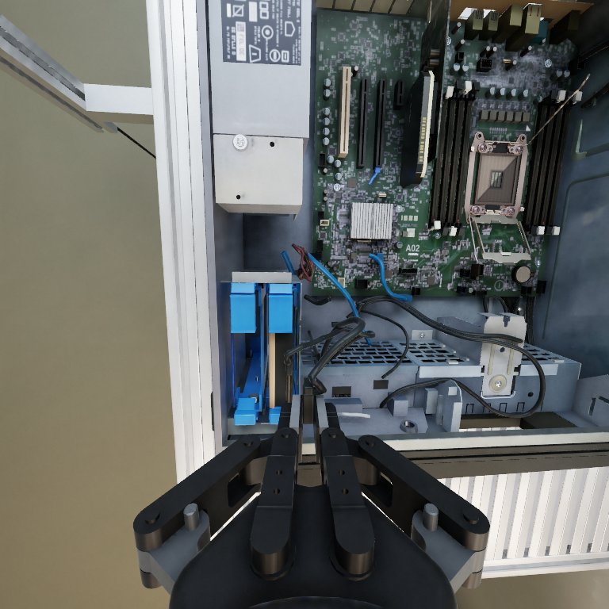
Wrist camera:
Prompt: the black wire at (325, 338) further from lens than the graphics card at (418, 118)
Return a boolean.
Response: False

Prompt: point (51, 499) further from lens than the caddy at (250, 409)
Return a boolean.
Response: True

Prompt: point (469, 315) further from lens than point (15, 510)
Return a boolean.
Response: False

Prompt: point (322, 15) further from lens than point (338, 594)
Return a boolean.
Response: True

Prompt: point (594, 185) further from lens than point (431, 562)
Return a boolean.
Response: True

